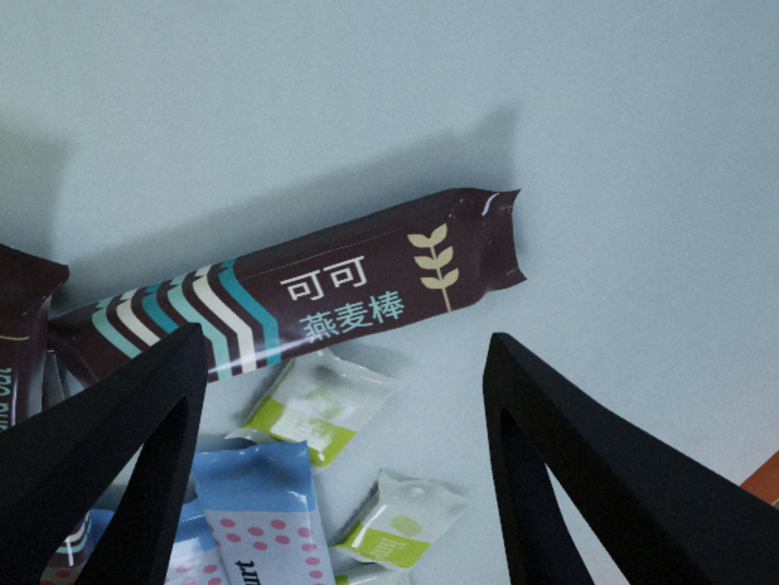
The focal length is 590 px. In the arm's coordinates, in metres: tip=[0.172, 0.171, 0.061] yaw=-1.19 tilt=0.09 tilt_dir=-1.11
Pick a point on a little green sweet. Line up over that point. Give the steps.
Little green sweet: at (388, 523)
Where the gripper would land: (331, 216)
Gap right in the picture ≈ 0.024 m
Gap up in the picture ≈ -0.137 m
Picture right, in the arm's axes = (cos(yaw), sin(yaw)) = (cos(-1.19), sin(-1.19)) = (0.372, -0.928)
Picture up, in the arm's axes = (-sin(yaw), cos(yaw)) = (0.928, 0.372)
Move = gap right * picture right + gap up * picture up = 0.024 * (0.372, -0.928) + (-0.137) * (0.928, 0.372) = (-0.118, -0.073) m
New position = tip + move = (0.172, 0.171) + (-0.118, -0.073) = (0.054, 0.098) m
Distance to move = sqrt((-0.118)^2 + (-0.073)^2) = 0.139 m
Lined up to begin with (within 0.02 m)? 0.139 >= 0.02, so no
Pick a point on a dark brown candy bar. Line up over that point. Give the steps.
Dark brown candy bar: at (240, 313)
Where the gripper would land: (331, 216)
Gap right in the picture ≈ -0.027 m
Gap up in the picture ≈ -0.022 m
Picture right, in the arm's axes = (cos(yaw), sin(yaw)) = (cos(-1.19), sin(-1.19)) = (0.372, -0.928)
Picture up, in the arm's axes = (-sin(yaw), cos(yaw)) = (0.928, 0.372)
Move = gap right * picture right + gap up * picture up = -0.027 * (0.372, -0.928) + (-0.022) * (0.928, 0.372) = (-0.030, 0.017) m
New position = tip + move = (0.172, 0.171) + (-0.030, 0.017) = (0.142, 0.188) m
Distance to move = sqrt((-0.030)^2 + 0.017^2) = 0.034 m
Lined up to begin with (within 0.02 m)? 0.034 >= 0.02, so no
